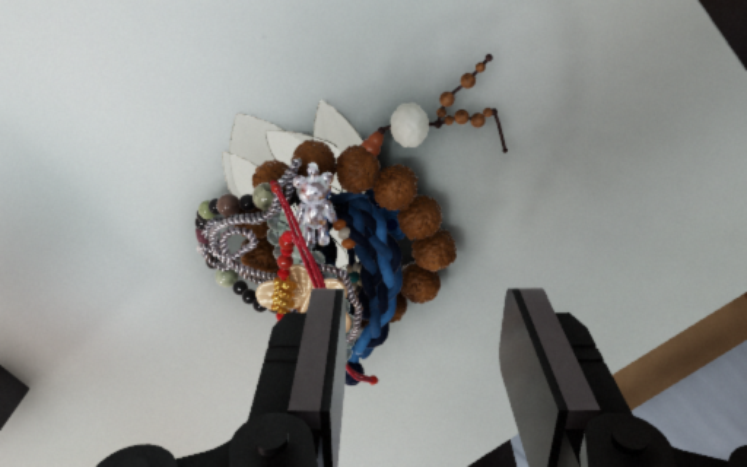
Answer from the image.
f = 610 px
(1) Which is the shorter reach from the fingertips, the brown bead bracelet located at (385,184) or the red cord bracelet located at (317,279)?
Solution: the red cord bracelet
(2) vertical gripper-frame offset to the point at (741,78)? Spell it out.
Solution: up by two centimetres
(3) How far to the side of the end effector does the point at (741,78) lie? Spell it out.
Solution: right by thirteen centimetres
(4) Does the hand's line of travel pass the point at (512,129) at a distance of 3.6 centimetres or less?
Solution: no
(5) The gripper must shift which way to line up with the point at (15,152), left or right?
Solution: left
